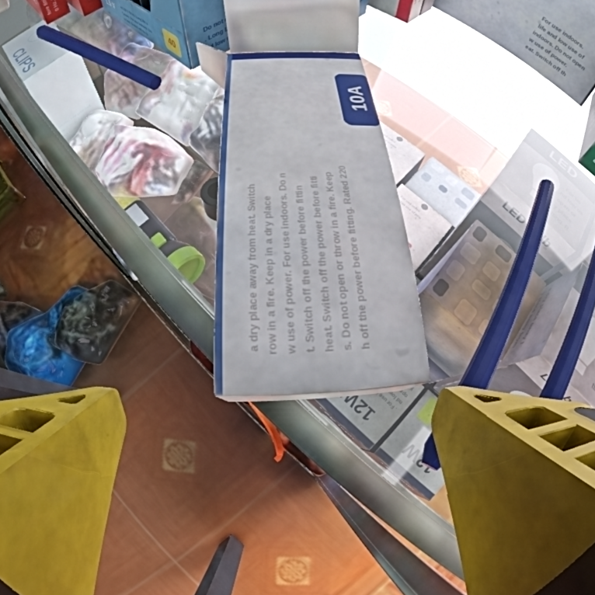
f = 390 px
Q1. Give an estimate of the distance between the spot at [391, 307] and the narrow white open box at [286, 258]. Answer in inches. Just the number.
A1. 1.3

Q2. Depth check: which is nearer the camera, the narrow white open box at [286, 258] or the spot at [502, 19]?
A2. narrow white open box at [286, 258]

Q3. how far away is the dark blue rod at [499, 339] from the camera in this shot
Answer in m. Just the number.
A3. 0.123

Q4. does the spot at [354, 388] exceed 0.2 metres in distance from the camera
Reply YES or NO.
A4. NO

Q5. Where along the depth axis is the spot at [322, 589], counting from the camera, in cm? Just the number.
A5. 76.7

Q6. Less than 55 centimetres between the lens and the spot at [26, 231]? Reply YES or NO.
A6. NO

